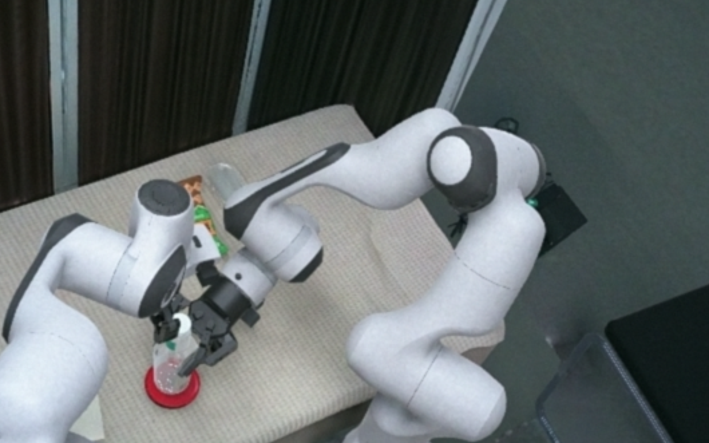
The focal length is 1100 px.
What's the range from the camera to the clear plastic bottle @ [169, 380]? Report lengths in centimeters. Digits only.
185

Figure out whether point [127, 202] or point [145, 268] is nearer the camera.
point [145, 268]

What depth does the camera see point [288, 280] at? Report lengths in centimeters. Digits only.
180

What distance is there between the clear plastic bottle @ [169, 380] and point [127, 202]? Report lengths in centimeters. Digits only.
43

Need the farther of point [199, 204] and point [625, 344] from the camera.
point [625, 344]

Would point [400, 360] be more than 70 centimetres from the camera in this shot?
yes

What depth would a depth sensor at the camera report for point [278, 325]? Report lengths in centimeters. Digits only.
205

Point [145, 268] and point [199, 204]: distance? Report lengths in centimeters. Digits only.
74

